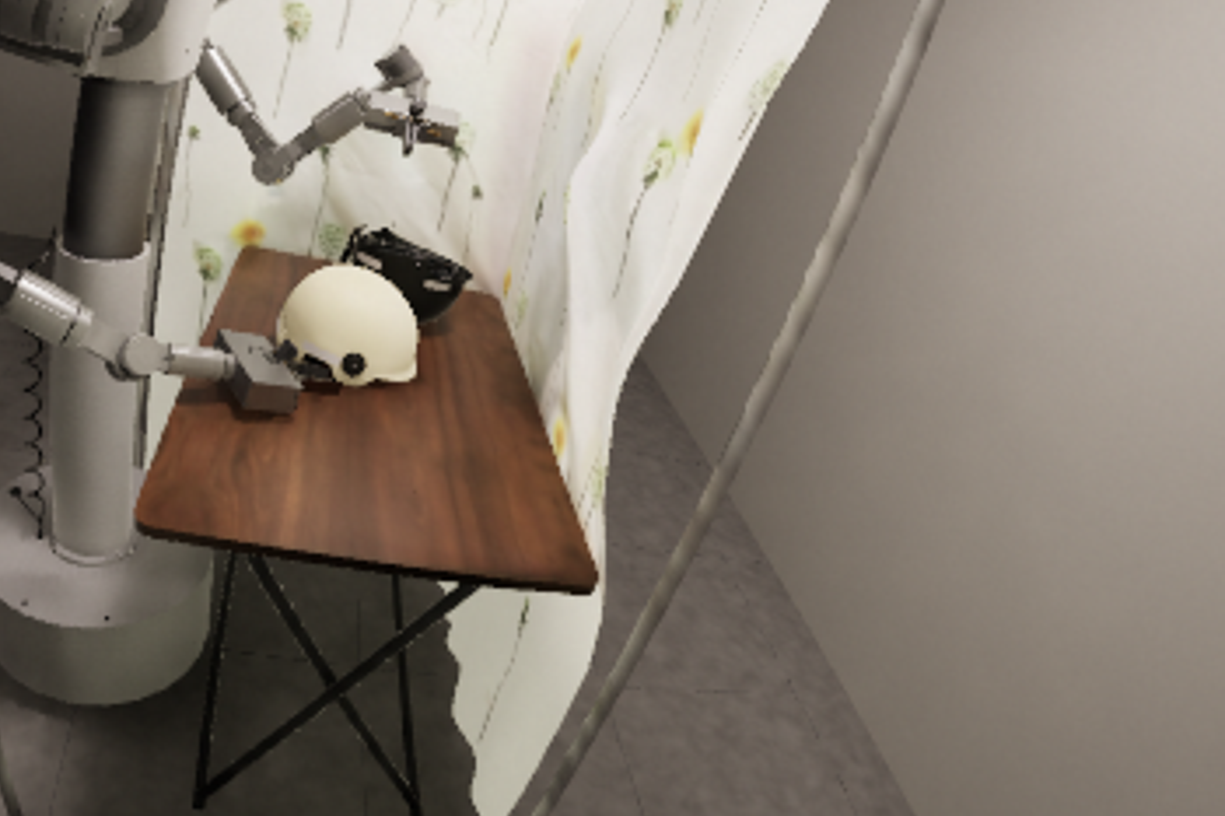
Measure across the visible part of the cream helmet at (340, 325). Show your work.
True size: about 23.4 cm
Opposite edges: (277, 325), (416, 325)
Apparent size = 416 - 277 = 139 px
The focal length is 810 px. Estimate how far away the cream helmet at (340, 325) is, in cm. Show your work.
Distance from the camera = focal length * true size / apparent size = 810 * 23.4 / 139 = 136.4 cm
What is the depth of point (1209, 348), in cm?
126.4
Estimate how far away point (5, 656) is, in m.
1.28
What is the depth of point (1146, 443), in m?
1.40
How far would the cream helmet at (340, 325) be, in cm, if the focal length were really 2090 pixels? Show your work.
Distance from the camera = focal length * true size / apparent size = 2090 * 23.4 / 139 = 351.8 cm
